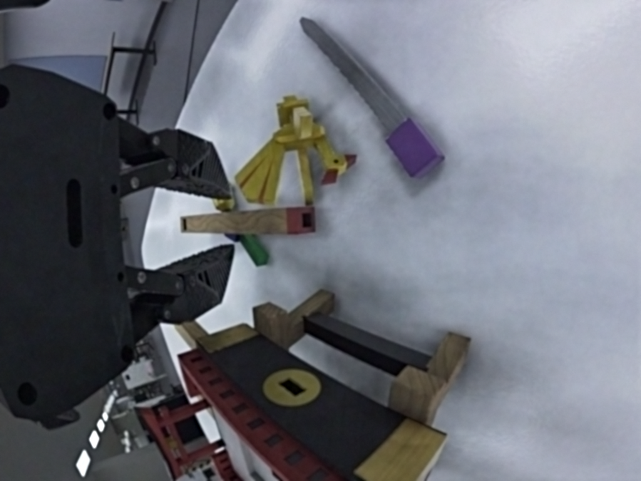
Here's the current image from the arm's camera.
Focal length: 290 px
From the viewpoint of this photo, the phoenix at pixel (258,180) is 13.3 cm away.
From where the picture was taken, the trestle at pixel (429,389) is about 7.9 cm away.
The distance from the camera to the green bar at pixel (248,243) comes out to 21.6 cm.
The camera is separated from the point at (500,298) by 10.2 cm.
From the viewpoint of this photo, the point at (329,215) is 16.4 cm away.
